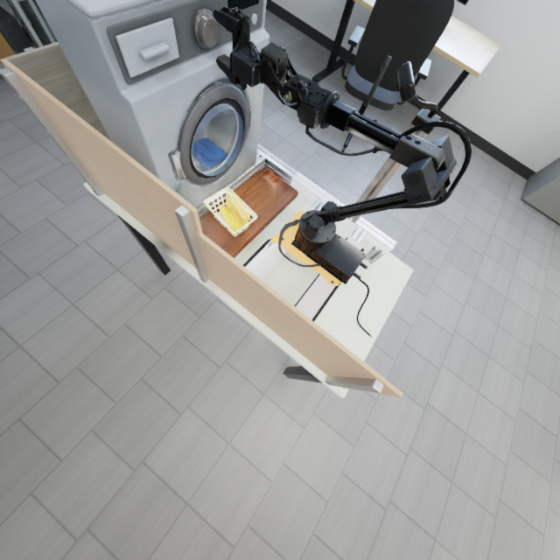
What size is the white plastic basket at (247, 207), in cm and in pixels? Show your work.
Actual size ≈ 15.3 cm
Edge pixels: (213, 194), (247, 227)
Size in the image = sqrt((247 - 213)^2 + (227 - 194)^2) = 47 px
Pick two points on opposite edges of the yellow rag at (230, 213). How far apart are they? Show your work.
Actual size ≈ 7.7 cm
Edge pixels: (224, 220), (241, 204)
Size in the image = sqrt((241 - 224)^2 + (220 - 204)^2) = 23 px
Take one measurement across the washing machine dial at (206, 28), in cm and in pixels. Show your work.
Actual size ≈ 4.5 cm
Edge pixels: (193, 28), (218, 28)
Size in the image = 218 - 193 = 25 px
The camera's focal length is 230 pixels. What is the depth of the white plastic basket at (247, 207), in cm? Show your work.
Depth = focal length * actual size / size in the image = 230 * 15.3 / 47 = 74.9 cm
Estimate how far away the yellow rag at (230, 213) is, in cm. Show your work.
Depth = focal length * actual size / size in the image = 230 * 7.7 / 23 = 77.0 cm
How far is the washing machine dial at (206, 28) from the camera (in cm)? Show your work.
Depth = focal length * actual size / size in the image = 230 * 4.5 / 25 = 41.4 cm
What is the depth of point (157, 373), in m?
1.323
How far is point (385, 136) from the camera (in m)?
0.338
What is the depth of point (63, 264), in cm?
144.4
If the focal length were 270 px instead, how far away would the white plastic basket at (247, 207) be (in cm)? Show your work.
Depth = focal length * actual size / size in the image = 270 * 15.3 / 47 = 87.9 cm
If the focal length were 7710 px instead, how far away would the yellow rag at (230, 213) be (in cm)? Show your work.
Depth = focal length * actual size / size in the image = 7710 * 7.7 / 23 = 2581.2 cm
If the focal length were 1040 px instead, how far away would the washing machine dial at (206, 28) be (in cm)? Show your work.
Depth = focal length * actual size / size in the image = 1040 * 4.5 / 25 = 187.2 cm
